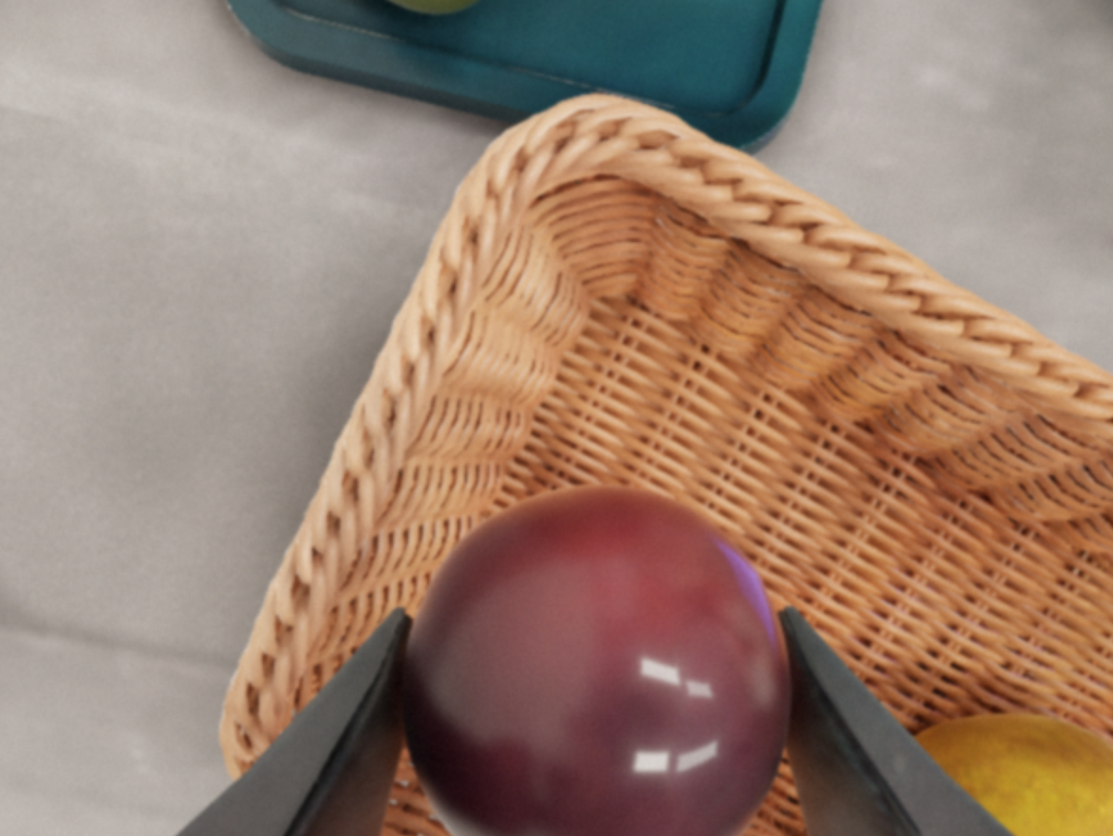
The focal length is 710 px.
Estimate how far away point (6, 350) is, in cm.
21.8
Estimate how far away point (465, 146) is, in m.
0.208
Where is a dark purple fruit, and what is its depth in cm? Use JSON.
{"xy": [565, 621], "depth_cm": 9.0}
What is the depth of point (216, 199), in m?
0.210
